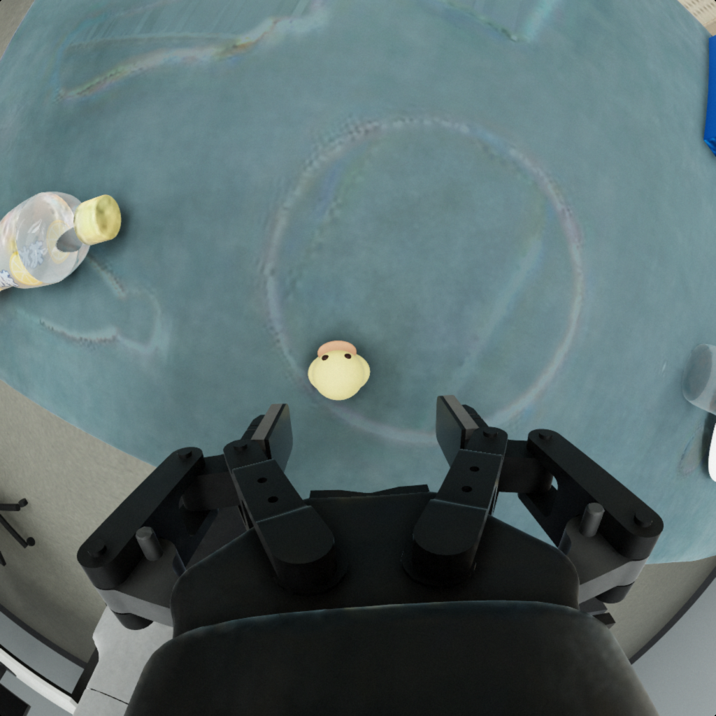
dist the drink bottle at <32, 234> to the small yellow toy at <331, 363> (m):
0.207
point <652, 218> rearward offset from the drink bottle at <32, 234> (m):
0.061
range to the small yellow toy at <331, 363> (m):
0.190
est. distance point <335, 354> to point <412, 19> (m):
0.244
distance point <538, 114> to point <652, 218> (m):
0.128
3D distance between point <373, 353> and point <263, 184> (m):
0.128
